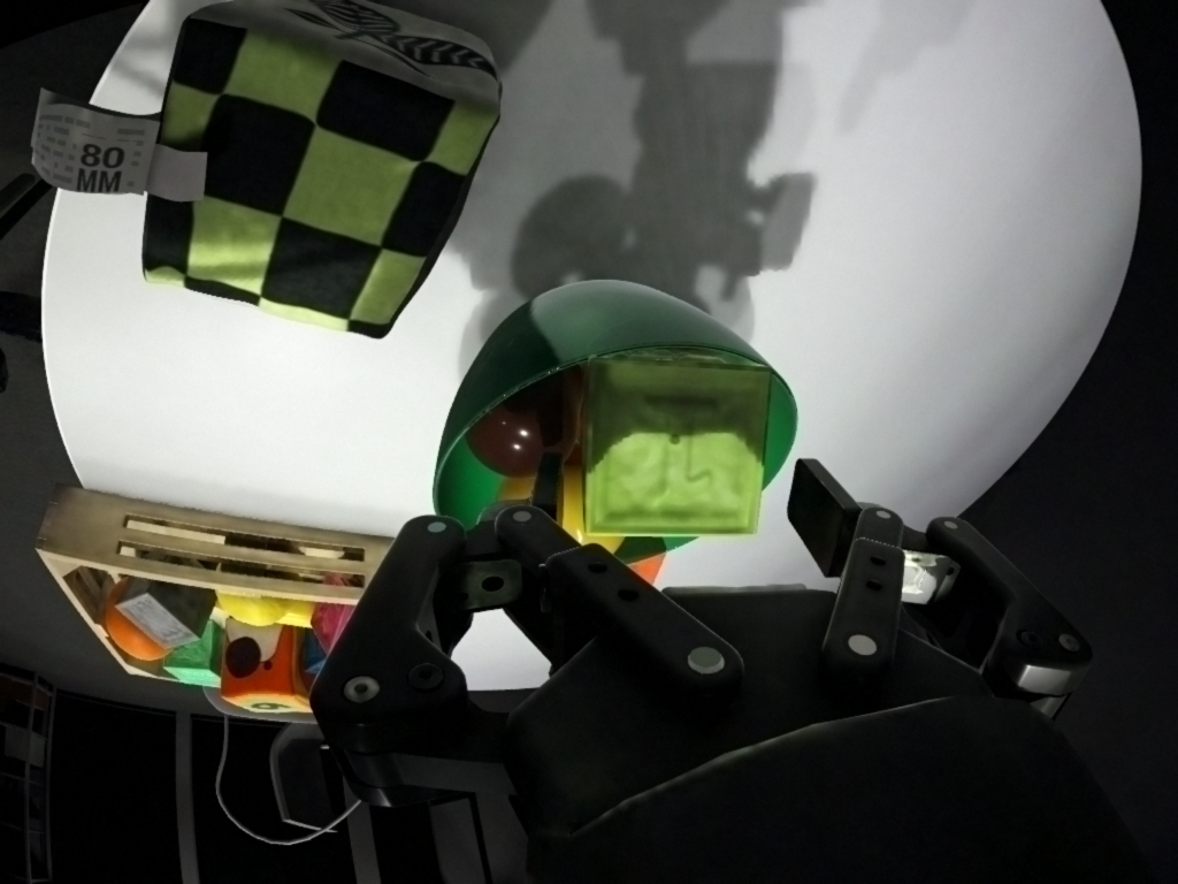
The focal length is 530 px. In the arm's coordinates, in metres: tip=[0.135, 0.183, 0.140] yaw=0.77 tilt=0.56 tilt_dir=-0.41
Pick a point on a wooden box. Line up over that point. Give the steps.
Wooden box: at (312, 553)
Going straight down, the gripper lands at: (641, 379)
Error right in the image ~ -0.211 m
Error up in the image ~ -0.185 m
Image right, in the arm's axes = (cos(yaw), sin(yaw)) = (cos(0.77), sin(0.77)) = (0.718, 0.696)
Image up, in the arm's axes = (-sin(yaw), cos(yaw)) = (-0.696, 0.718)
Move = error right * image right + error up * image up = -0.211 * (0.718, 0.696) + (-0.185) * (-0.696, 0.718) = (-0.023, -0.280) m
Goal = tip + move = (0.135, 0.183) + (-0.023, -0.280) = (0.112, -0.097) m
Length of the move = sqrt((-0.023)**2 + (-0.280)**2) = 0.281 m
Lined up already (within 0.02 m)? 0.281 >= 0.02, so no
